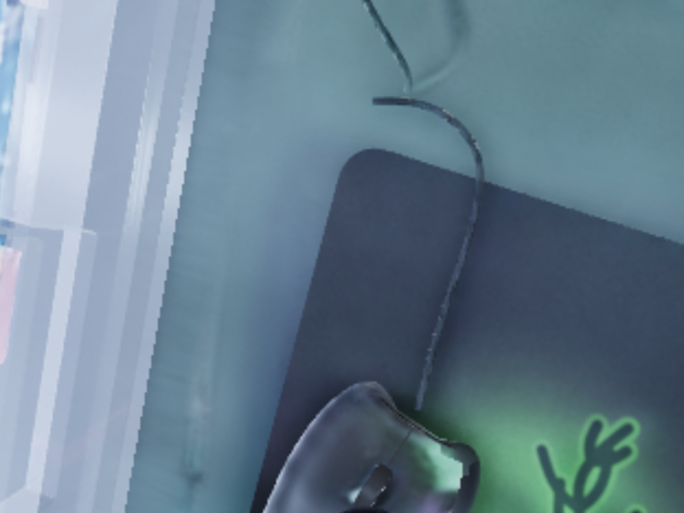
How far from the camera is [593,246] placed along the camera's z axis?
0.792 feet

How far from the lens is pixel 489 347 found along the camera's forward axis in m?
0.257

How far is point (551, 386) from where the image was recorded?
0.820 feet

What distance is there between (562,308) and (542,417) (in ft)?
0.128

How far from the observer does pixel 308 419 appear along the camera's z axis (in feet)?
0.930

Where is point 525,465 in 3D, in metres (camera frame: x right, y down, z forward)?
(0.064, 0.073, 0.255)

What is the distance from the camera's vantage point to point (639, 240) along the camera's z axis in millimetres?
236

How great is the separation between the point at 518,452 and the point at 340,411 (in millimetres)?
64

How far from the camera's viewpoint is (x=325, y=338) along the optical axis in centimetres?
27.8

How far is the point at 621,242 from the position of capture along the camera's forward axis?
0.238m

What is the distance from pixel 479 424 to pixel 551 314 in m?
0.047

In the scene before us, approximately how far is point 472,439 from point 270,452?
79 millimetres

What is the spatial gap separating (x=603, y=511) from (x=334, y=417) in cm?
9.8

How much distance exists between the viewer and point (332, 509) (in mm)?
248

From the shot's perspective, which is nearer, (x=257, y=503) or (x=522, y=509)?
(x=522, y=509)

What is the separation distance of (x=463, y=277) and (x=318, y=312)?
56mm

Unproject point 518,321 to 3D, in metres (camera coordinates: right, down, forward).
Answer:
(0.061, 0.022, 0.252)

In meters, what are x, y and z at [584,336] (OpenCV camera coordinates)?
(0.082, 0.027, 0.245)

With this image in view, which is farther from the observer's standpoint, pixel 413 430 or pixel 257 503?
pixel 257 503

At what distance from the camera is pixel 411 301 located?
0.265m
